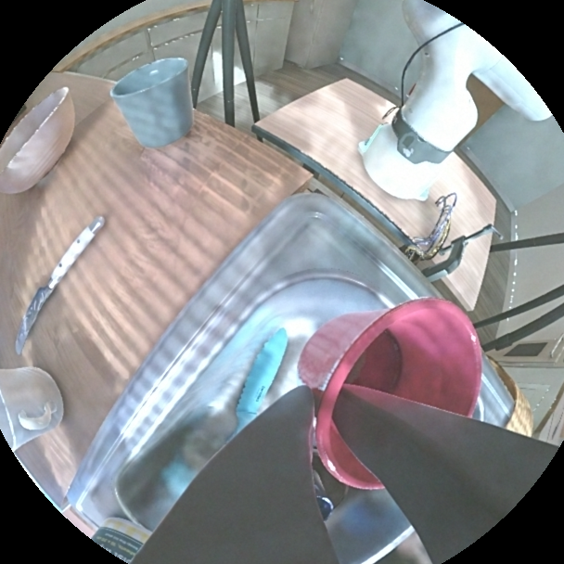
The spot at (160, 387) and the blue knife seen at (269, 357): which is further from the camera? the blue knife seen at (269, 357)
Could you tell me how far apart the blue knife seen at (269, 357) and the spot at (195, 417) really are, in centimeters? 16.6 centimetres
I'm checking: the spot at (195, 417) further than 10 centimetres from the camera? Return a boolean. true
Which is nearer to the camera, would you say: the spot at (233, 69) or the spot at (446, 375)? the spot at (446, 375)
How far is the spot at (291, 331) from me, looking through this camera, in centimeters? 34.5 centimetres
